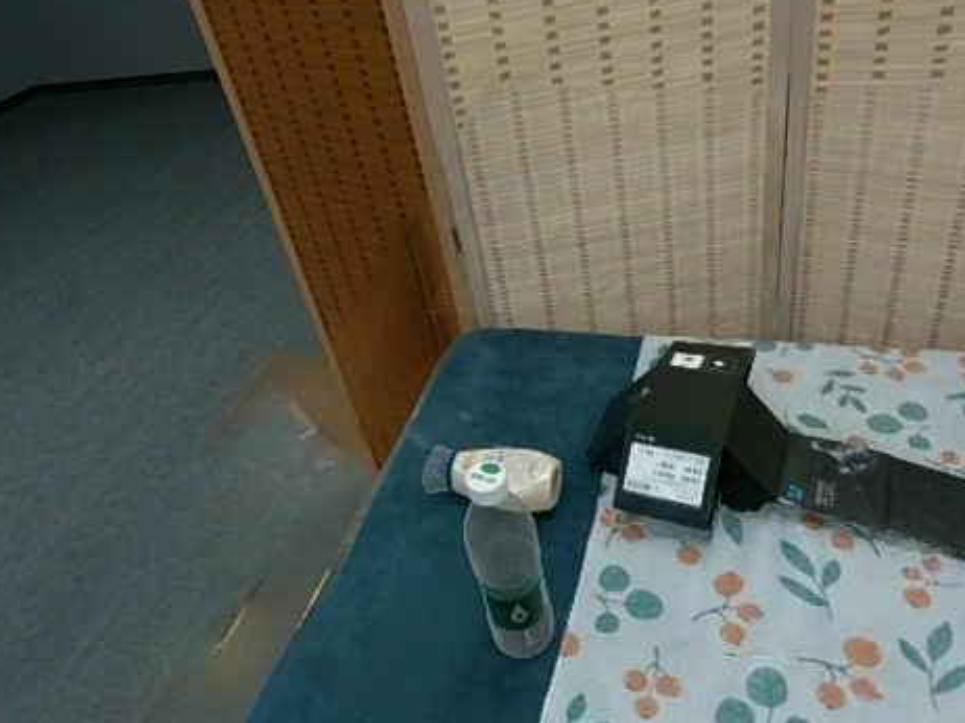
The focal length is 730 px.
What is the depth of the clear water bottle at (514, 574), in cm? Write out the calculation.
Physical size ≈ 5.3 cm
Edges: (480, 585), (540, 567)
Size in the image = √((540 − 480)² + (585 − 567)²) = 63 px
Distance = focal length × physical size / size in the image = 730 × 5.3 / 63 = 61.4 cm
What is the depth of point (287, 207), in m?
1.36
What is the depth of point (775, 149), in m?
1.05
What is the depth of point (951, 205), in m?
1.01
